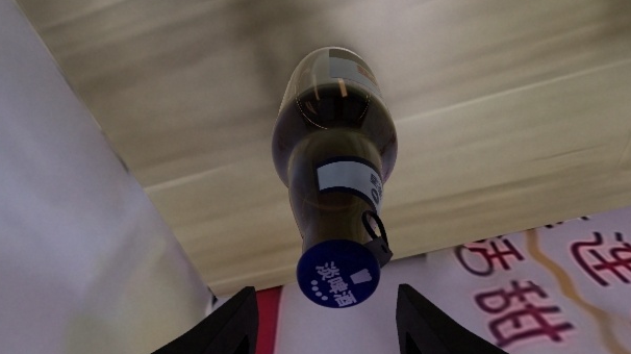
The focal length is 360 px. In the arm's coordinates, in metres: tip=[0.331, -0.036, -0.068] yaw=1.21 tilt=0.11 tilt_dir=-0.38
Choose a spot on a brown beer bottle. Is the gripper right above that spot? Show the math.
Brown beer bottle: at (338, 108)
Going straight down, the gripper lands at: (327, 288)
Gap right in the image ≈ 0.005 m
Gap up in the image ≈ 0.031 m
Image right, in the arm's axes = (cos(yaw), sin(yaw)) = (cos(1.21), sin(1.21)) = (0.353, 0.936)
Image up, in the arm's axes = (-sin(yaw), cos(yaw)) = (-0.936, 0.353)
Move = gap right × image right + gap up × image up = 0.005 × (0.353, 0.936) + 0.031 × (-0.936, 0.353) = (-0.027, 0.016) m
Goal = tip + move = (0.331, -0.036) + (-0.027, 0.016) = (0.304, -0.020) m
Length of the move = √((-0.027)² + 0.016²) = 0.031 m
Lined up (within 0.02 m)? 0.031 ≥ 0.02, so no
